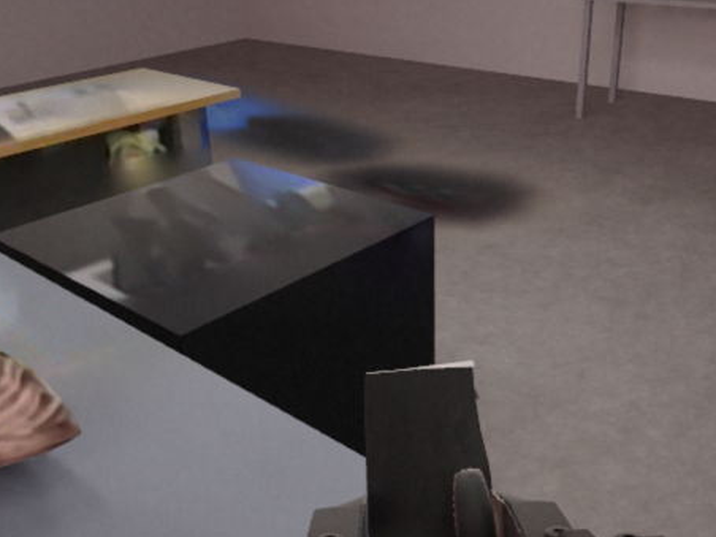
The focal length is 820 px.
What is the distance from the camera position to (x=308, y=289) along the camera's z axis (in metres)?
1.733

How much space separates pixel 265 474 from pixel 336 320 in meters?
0.837

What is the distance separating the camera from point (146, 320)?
158.6cm

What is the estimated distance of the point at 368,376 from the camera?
0.246 m

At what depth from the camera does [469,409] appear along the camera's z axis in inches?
9.33

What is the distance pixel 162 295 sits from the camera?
1666 mm

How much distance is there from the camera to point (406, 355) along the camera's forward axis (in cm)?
206.8

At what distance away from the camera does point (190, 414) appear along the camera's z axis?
3.703ft

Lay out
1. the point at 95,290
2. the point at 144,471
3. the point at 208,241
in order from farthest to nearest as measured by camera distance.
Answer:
the point at 208,241
the point at 95,290
the point at 144,471

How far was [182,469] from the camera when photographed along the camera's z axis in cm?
102.3

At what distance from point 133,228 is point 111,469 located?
1050mm

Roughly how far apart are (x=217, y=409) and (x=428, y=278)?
999mm

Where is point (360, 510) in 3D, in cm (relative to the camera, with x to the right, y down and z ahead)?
(0.1, 5.7, 19.2)

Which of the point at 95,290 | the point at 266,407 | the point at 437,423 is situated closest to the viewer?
the point at 437,423

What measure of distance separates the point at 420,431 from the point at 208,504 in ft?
2.585

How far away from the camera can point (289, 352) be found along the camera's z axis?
5.717ft

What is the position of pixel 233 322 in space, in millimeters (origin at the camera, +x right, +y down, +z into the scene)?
(-240, 104, 1602)

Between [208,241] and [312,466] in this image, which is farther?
[208,241]

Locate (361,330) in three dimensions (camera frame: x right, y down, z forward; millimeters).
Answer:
(9, 143, 1906)

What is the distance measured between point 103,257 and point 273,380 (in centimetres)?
48.0

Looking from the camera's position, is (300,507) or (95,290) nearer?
(300,507)

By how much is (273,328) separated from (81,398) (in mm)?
559
